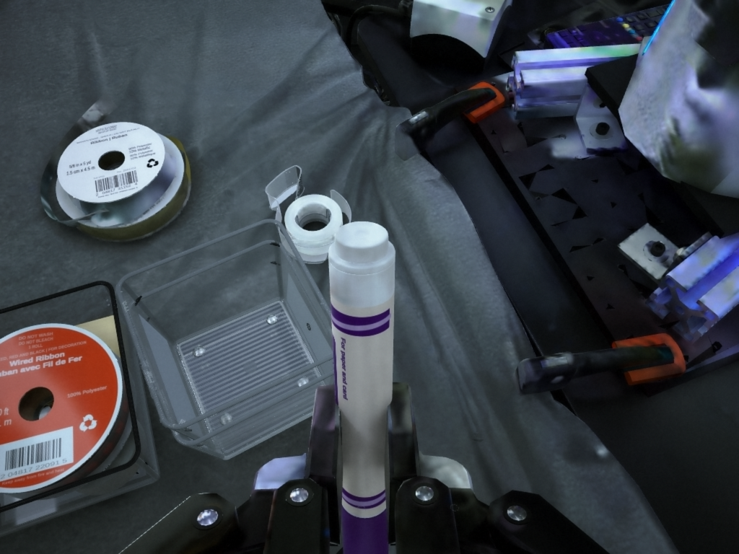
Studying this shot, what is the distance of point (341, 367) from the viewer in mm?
151

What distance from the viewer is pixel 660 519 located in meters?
0.369

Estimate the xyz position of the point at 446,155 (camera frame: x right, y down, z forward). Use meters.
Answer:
(0.065, -0.103, 0.521)

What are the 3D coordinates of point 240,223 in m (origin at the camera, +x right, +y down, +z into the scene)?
(-0.102, -0.042, 0.485)

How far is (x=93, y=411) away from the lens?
1.163 ft

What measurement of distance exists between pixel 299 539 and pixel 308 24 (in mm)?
583

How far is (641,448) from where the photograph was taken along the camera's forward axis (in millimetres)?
391

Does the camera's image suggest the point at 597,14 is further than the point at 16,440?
Yes

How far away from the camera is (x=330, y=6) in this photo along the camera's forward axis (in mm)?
1603

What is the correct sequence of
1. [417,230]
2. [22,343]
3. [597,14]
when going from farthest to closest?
[597,14], [417,230], [22,343]

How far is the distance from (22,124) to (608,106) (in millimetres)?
496

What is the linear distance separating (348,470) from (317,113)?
1.407 feet

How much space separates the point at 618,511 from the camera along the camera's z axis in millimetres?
364

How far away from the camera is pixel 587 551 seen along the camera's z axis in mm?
116

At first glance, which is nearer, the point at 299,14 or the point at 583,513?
the point at 583,513

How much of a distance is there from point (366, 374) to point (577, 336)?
319 millimetres

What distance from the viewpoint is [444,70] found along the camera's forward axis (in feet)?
1.888
